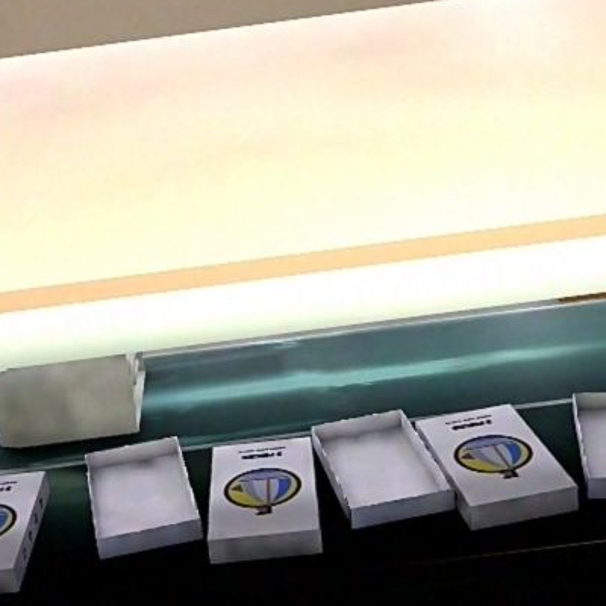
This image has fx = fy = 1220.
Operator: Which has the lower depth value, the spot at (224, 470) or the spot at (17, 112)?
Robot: The spot at (17, 112).
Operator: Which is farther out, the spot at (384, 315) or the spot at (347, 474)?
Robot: It's the spot at (347, 474).
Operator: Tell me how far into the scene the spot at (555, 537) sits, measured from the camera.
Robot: Looks like 118.5 cm.
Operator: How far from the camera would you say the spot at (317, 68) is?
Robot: Roughly 102.9 cm from the viewpoint.
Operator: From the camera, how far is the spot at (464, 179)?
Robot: Maybe 69.4 cm.
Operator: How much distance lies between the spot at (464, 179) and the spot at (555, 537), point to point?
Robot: Close to 59.2 cm.
